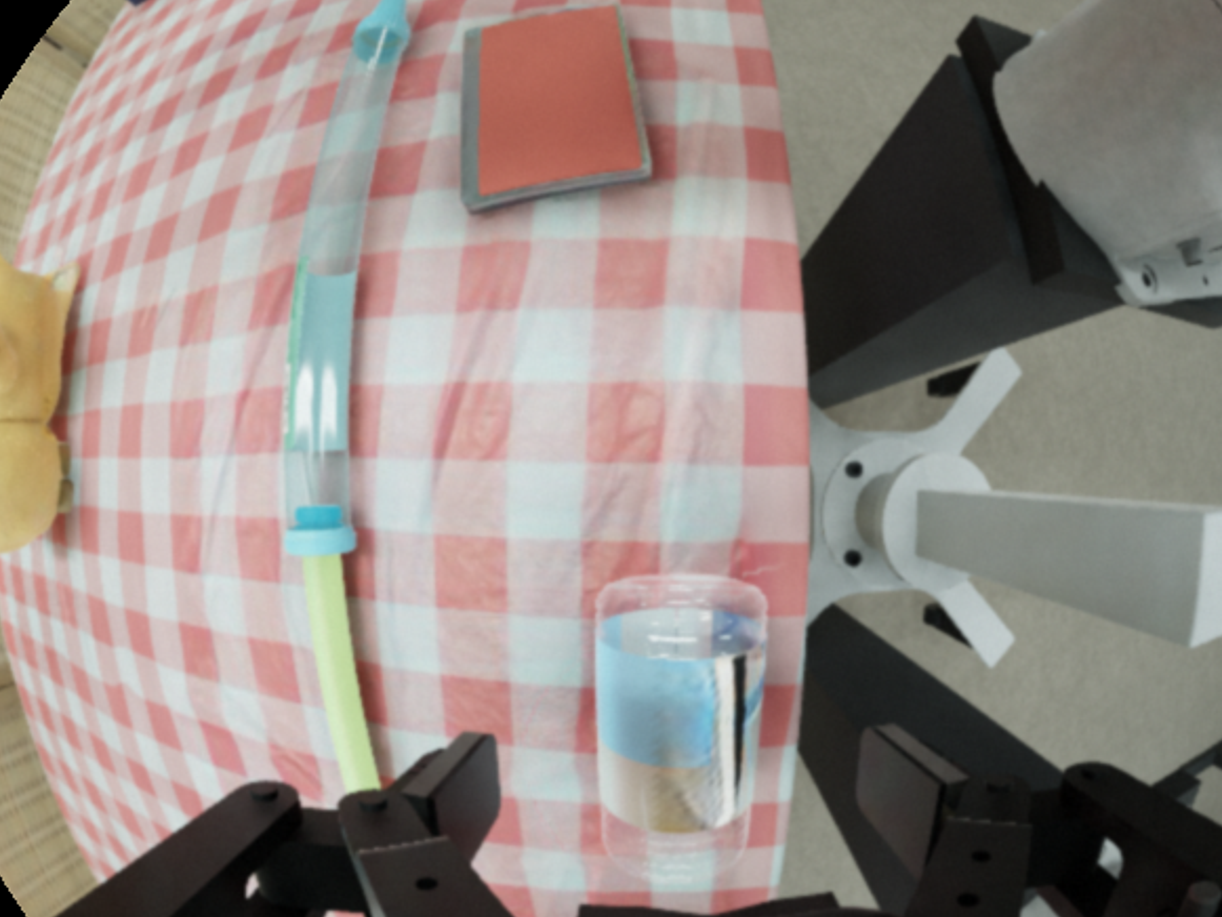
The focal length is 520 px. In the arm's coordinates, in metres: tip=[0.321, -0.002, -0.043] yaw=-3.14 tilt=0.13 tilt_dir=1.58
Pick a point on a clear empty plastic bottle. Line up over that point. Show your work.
Clear empty plastic bottle: pixel (686, 741)
Spot straight below the gripper: (674, 707)
Gap right in the image ≈ 0.004 m
Gap up in the image ≈ -0.012 m
Image right, in the arm's axes = (cos(yaw), sin(yaw)) = (cos(-3.14), sin(-3.14)) = (-1.000, -0.002)
Image up, in the arm's axes = (-sin(yaw), cos(yaw)) = (0.002, -1.000)
Move = gap right · image right + gap up · image up = 0.004 · (-1.000, -0.002) + (-0.012) · (0.002, -1.000) = (-0.004, 0.012) m
Target = tip + move = (0.321, -0.002) + (-0.004, 0.012) = (0.317, 0.010) m
Distance to move = √((-0.004)² + 0.012²) = 0.013 m
Lined up to begin with (within 0.02 m)? 0.013 < 0.02, so yes
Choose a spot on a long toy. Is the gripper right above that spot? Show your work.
Long toy: pixel (354, 108)
Spot straight below the gripper: (674, 707)
Gap right in the image ≈ -0.144 m
Gap up in the image ≈ 0.240 m
Image right, in the arm's axes = (cos(yaw), sin(yaw)) = (cos(-3.14), sin(-3.14)) = (-1.000, -0.002)
Image up, in the arm's axes = (-sin(yaw), cos(yaw)) = (0.002, -1.000)
Move = gap right · image right + gap up · image up = -0.144 · (-1.000, -0.002) + 0.240 · (0.002, -1.000) = (0.144, -0.240) m
Target = tip + move = (0.321, -0.002) + (0.144, -0.240) = (0.465, -0.242) m
Distance to move = √(0.144² + (-0.240)²) = 0.280 m
Lined up (within 0.02 m)? 0.280 ≥ 0.02, so no
